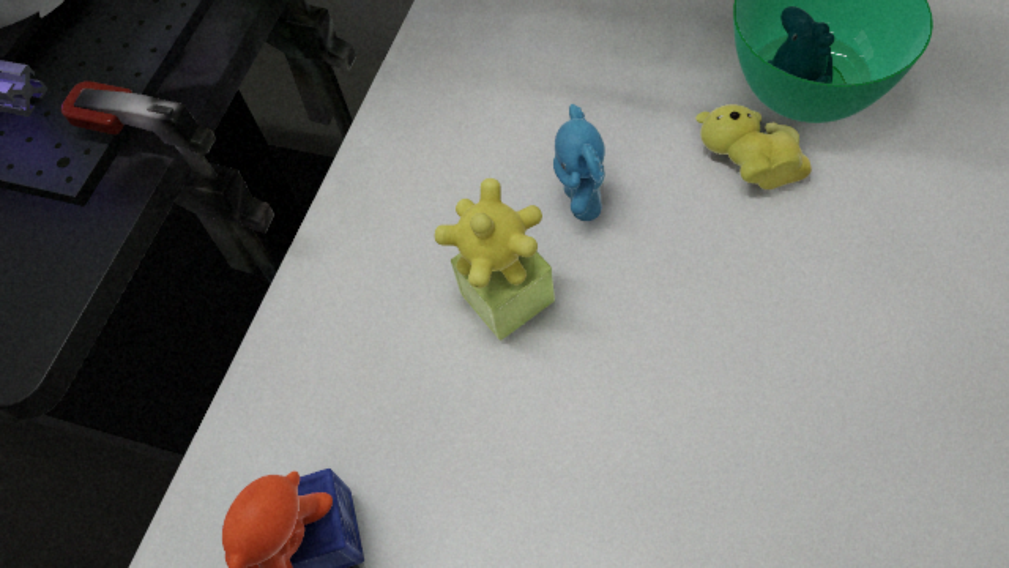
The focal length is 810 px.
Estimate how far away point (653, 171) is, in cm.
68.9
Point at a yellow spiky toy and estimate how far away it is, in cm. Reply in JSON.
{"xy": [484, 223], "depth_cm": 53.1}
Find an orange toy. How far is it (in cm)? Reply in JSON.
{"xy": [276, 516], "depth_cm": 44.6}
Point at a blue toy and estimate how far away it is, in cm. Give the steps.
Pixel: (574, 164)
Opposite edges: (579, 107), (579, 219)
Size in pixels = 219 - 107 = 112 px
True size ≈ 8.7 cm
Distance = focal length × true size / size in pixels = 810 × 8.7 / 112 = 62.9 cm
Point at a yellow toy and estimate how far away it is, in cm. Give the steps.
Pixel: (760, 155)
Opposite edges: (701, 125), (810, 172)
Size in pixels = √((810 - 701)² + (172 - 125)²) = 119 px
True size ≈ 9.5 cm
Distance = focal length × true size / size in pixels = 810 × 9.5 / 119 = 64.7 cm
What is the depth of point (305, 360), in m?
0.632
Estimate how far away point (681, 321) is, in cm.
62.0
